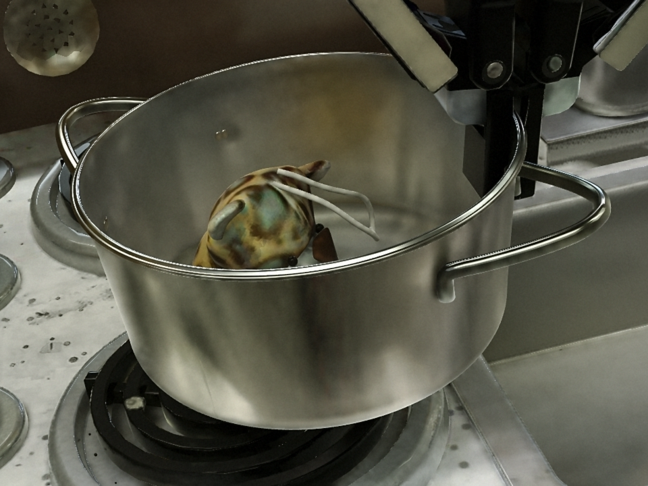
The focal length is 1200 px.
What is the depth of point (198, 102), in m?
0.393
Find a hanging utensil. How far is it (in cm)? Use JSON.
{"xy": [36, 63], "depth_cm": 54.5}
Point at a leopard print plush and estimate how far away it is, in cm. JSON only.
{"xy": [254, 226], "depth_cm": 32.5}
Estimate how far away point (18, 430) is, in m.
0.414
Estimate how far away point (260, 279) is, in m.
0.290
